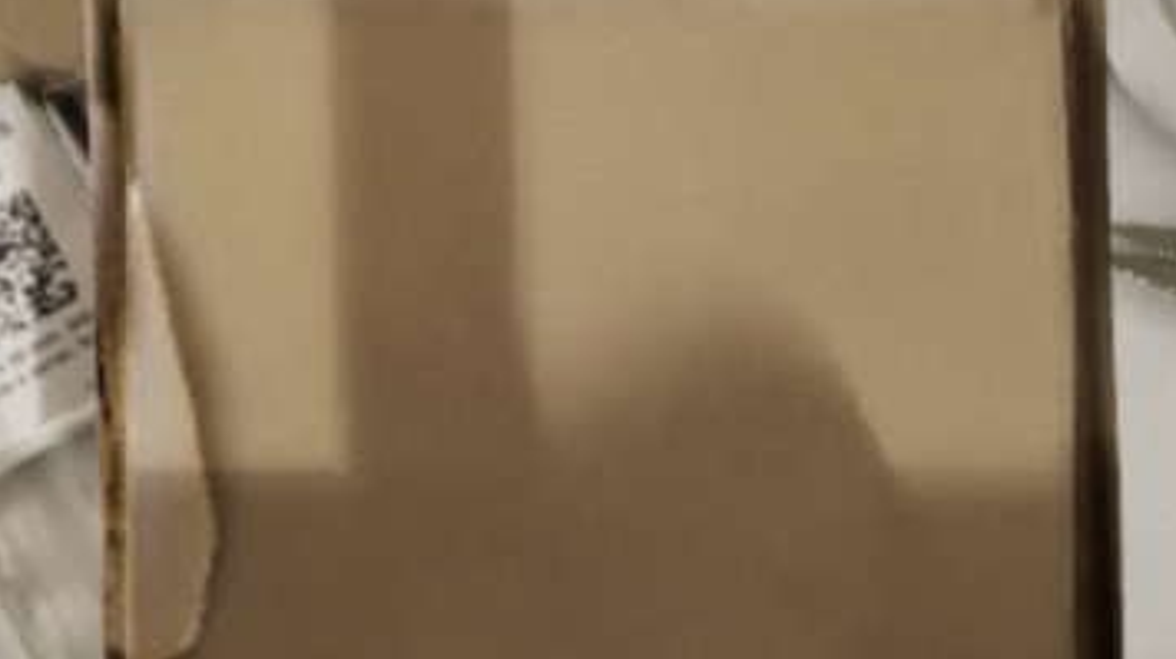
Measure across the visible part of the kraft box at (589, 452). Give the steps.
Real size ≈ 8.1 cm
Edge pixels: (99, 472), (1115, 431)
Size in the image = √((1115 - 99)² + (472 - 431)²) = 1017 px
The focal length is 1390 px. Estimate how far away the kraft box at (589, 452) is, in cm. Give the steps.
Distance from the camera = focal length × real size / size in the image = 1390 × 8.1 / 1017 = 11.1 cm
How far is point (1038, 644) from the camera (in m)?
0.112
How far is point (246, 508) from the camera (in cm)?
10.8
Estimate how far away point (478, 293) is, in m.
0.110
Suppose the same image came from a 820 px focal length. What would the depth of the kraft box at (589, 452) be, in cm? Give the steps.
Distance from the camera = focal length × real size / size in the image = 820 × 8.1 / 1017 = 6.5 cm
